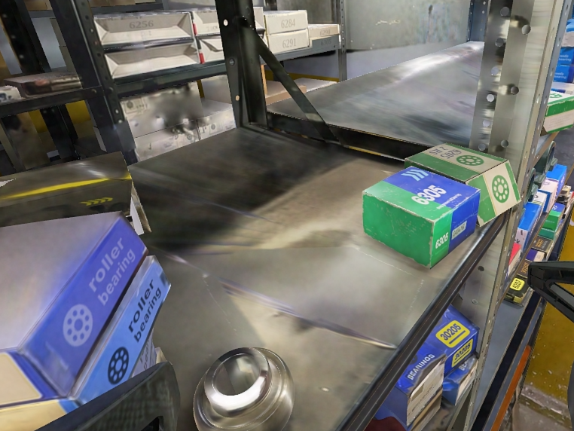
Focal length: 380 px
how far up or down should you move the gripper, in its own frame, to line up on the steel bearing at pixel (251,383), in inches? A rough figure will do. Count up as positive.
-3
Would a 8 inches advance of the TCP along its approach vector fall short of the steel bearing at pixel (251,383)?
No
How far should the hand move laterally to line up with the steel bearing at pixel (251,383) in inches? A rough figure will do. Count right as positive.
-2
